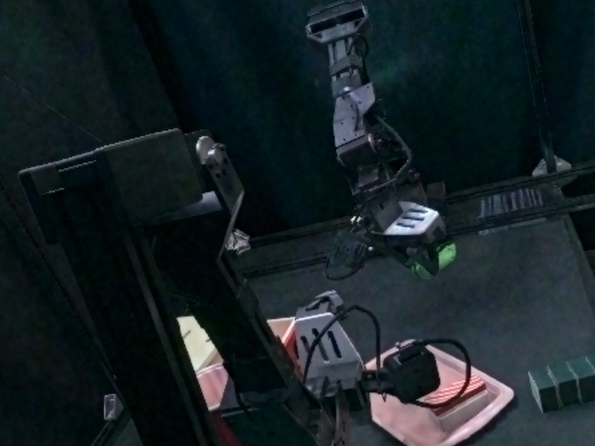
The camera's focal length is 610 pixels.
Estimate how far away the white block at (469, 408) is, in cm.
75.0
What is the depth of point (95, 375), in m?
0.959
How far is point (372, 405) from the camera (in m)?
0.822
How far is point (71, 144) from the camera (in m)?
1.008
